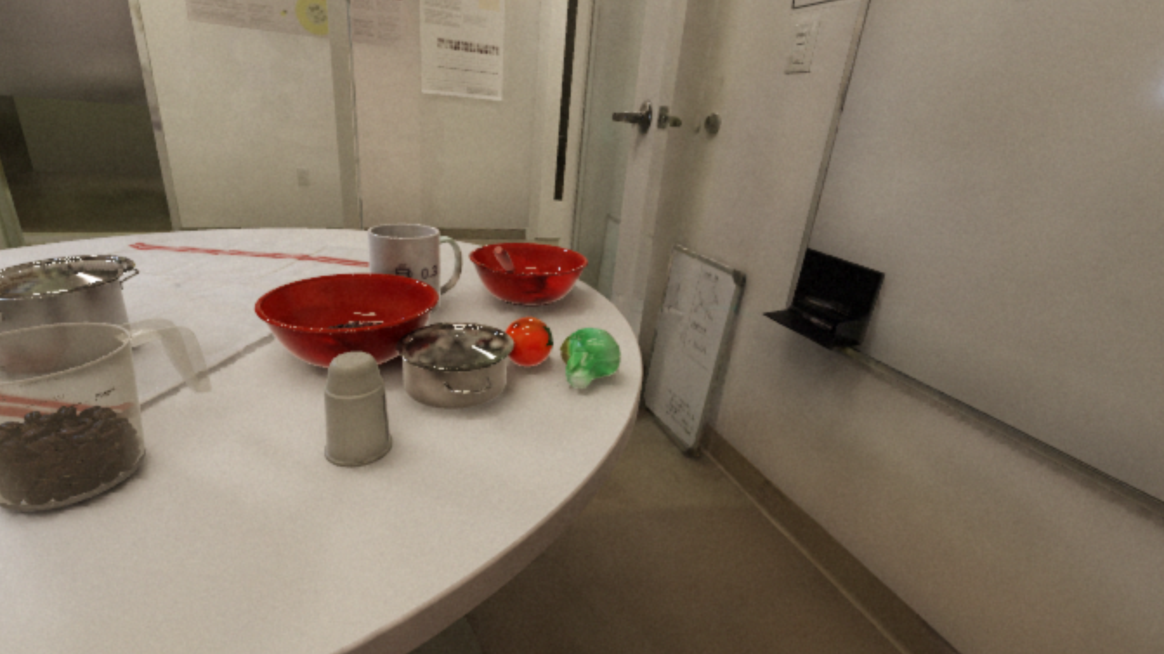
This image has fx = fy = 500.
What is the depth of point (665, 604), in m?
1.080
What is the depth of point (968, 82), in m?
0.850
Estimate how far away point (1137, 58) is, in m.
0.666
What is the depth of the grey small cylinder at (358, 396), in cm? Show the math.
True size ≈ 7.8 cm
Edges: (358, 352), (358, 466)
Apparent size = 466 − 352 = 114 px
Distance from the camera = focal length × true size / apparent size = 500 × 7.8 / 114 = 34.2 cm
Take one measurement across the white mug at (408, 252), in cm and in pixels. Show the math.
True size ≈ 12.6 cm
Edges: (370, 227), (454, 284)
Apparent size = √((454 − 370)² + (284 − 227)²) = 102 px
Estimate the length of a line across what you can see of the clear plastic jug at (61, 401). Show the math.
True size ≈ 11.3 cm
Edges: (42, 326), (86, 499)
Apparent size = √((86 − 42)² + (499 − 326)²) = 179 px
